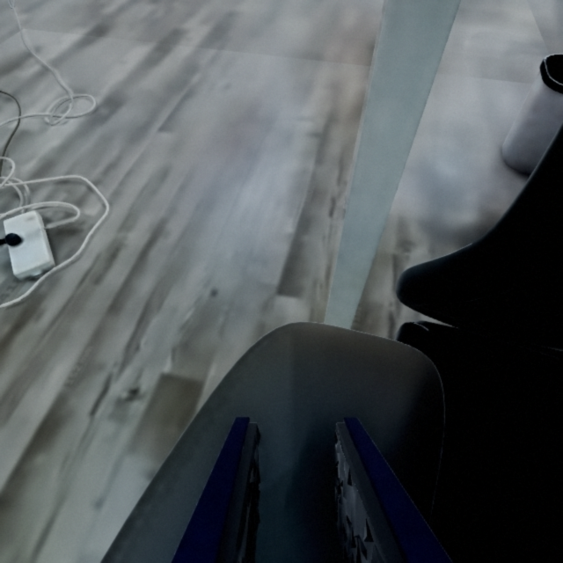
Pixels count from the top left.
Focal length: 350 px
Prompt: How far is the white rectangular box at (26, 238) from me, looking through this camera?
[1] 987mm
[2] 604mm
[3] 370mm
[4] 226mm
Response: 1

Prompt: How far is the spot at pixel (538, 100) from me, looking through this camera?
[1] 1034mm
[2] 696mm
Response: 1

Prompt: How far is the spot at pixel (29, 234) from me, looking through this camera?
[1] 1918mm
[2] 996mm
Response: 2

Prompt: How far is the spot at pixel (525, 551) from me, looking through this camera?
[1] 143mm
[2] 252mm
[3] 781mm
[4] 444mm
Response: 2

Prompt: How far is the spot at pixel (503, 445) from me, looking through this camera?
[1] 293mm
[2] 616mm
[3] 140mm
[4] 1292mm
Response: 1

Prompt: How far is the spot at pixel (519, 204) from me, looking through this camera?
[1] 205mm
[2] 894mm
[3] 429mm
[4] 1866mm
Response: 1

